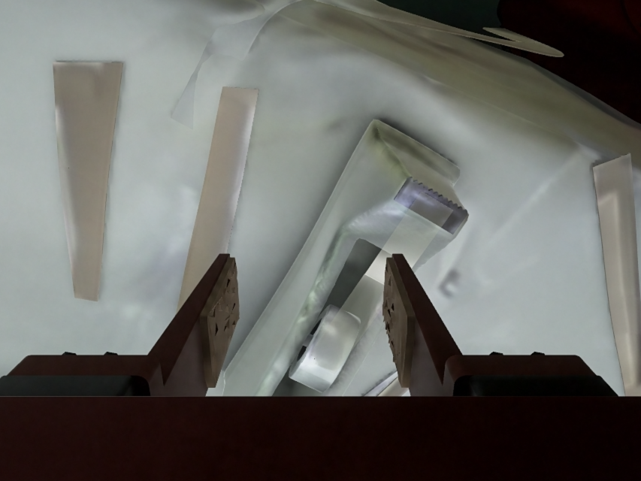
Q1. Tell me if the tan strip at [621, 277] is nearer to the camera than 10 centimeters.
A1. no

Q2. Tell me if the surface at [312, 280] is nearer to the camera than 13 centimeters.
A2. no

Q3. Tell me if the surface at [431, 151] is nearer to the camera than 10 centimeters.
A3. no

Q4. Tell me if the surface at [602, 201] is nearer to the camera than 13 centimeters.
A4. no

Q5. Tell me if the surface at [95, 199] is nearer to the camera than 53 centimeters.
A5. yes

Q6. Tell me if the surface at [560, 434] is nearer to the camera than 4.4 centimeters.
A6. no

